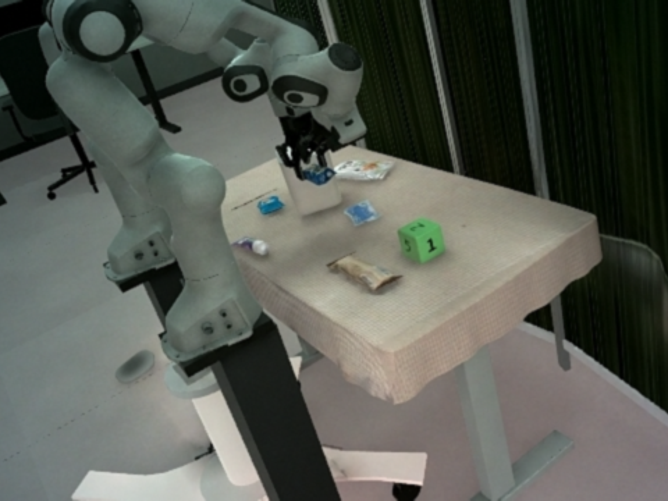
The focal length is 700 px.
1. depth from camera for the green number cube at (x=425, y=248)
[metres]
1.55 metres.
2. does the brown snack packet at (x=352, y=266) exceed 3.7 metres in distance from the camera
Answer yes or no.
No.
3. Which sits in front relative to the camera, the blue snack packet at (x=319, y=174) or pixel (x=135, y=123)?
Pixel (x=135, y=123).
